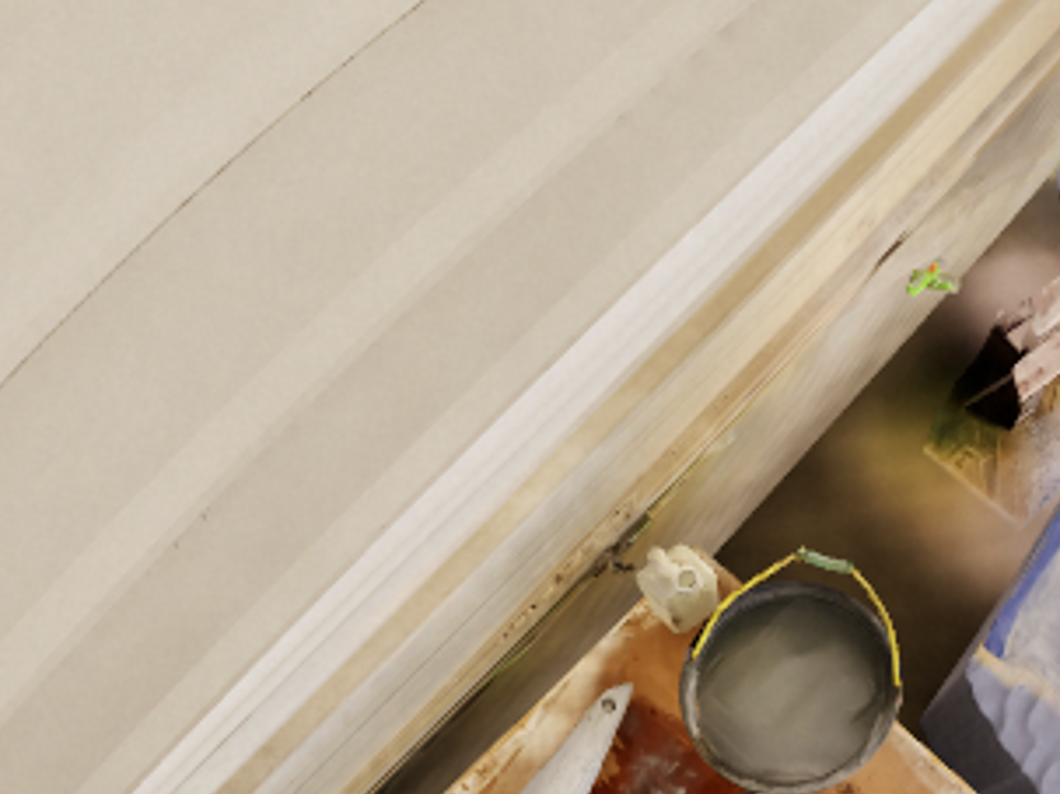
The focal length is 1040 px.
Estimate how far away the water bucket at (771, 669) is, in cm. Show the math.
Real size ≈ 28.3 cm
Opposite edges: (734, 594), (853, 772)
Size in pixels = √((853 − 734)² + (772 − 594)²) = 214 px
Depth = focal length × real size ÷ size in pixels = 1040 × 28.3 ÷ 214 = 137.5 cm
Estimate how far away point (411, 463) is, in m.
1.100
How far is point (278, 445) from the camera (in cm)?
92.1
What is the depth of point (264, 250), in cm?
75.9
